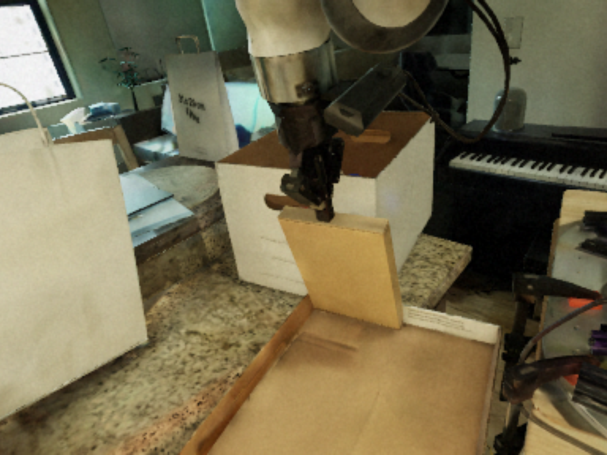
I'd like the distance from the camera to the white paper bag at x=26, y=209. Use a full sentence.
The depth at the white paper bag at x=26, y=209 is 51.4 centimetres.
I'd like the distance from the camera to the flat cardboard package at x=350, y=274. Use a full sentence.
The depth at the flat cardboard package at x=350, y=274 is 60.0 centimetres.
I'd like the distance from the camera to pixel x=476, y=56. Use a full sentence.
The depth at pixel x=476, y=56 is 178.7 centimetres.
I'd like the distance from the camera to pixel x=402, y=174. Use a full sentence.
The depth at pixel x=402, y=174 is 69.2 centimetres.
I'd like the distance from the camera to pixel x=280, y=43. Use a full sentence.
The depth at pixel x=280, y=43 is 37.6 centimetres.
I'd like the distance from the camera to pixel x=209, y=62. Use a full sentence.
The depth at pixel x=209, y=62 is 106.9 centimetres.
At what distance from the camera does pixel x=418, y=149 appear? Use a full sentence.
The camera is separated from pixel x=418, y=149 by 76.9 centimetres.
